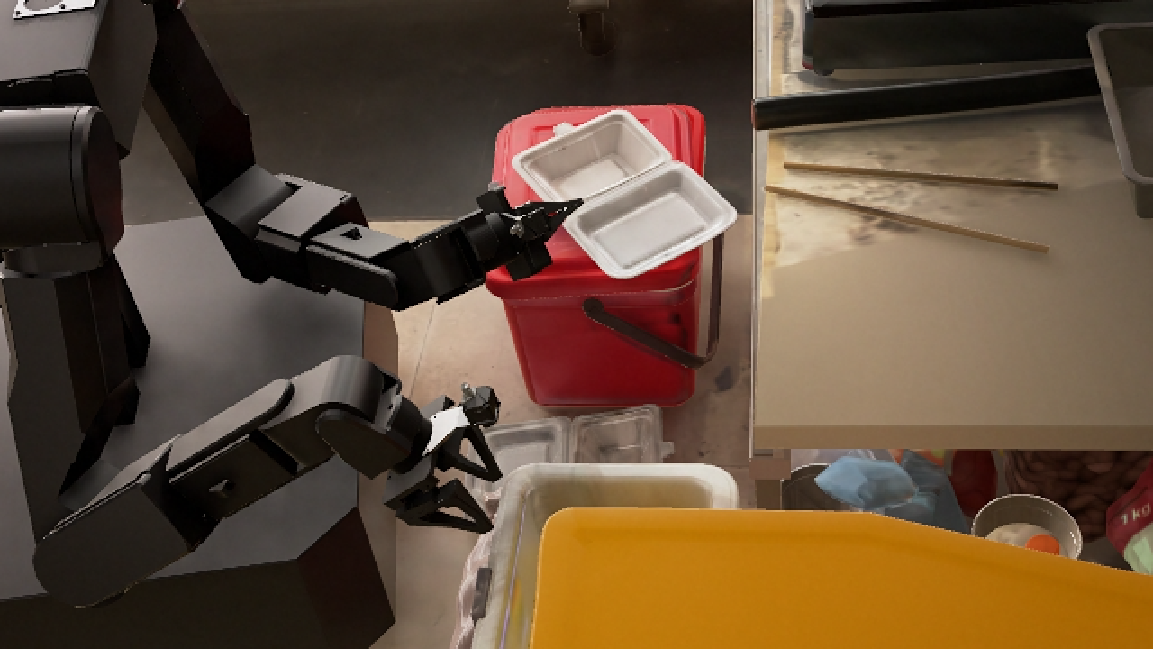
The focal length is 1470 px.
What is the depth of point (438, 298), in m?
1.564
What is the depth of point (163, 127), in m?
1.660
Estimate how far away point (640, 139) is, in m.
1.790
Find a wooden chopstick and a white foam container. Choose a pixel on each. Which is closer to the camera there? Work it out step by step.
Wooden chopstick: at (1029, 182), depth ≈ 124.2 cm
White foam container: at (636, 229), depth ≈ 170.2 cm
Depths: 124.2 < 170.2
Closer to the camera: wooden chopstick
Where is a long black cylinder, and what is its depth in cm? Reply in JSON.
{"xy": [889, 101], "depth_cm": 132.2}
